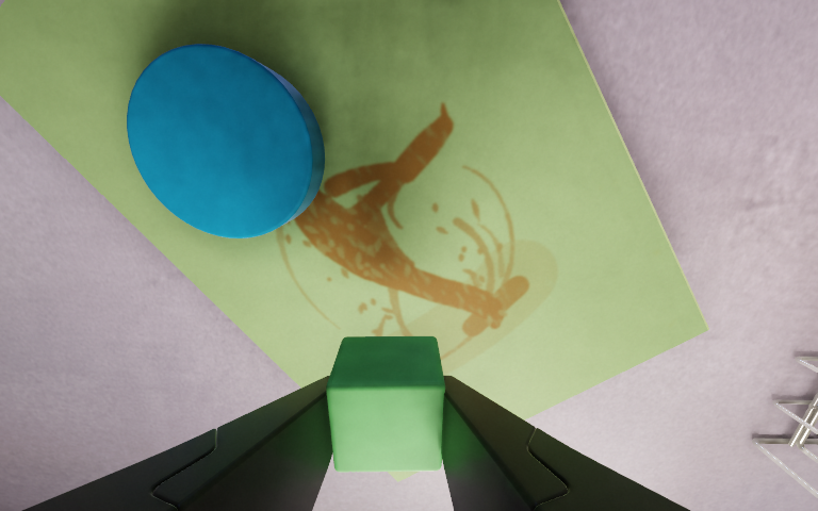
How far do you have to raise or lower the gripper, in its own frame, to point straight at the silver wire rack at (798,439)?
Down by 8.9cm.
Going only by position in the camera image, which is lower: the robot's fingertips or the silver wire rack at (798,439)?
The silver wire rack at (798,439).
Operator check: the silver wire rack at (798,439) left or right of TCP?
Right.
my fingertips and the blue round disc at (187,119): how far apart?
9.6cm.
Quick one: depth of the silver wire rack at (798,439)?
17.7cm.
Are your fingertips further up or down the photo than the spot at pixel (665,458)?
Up.
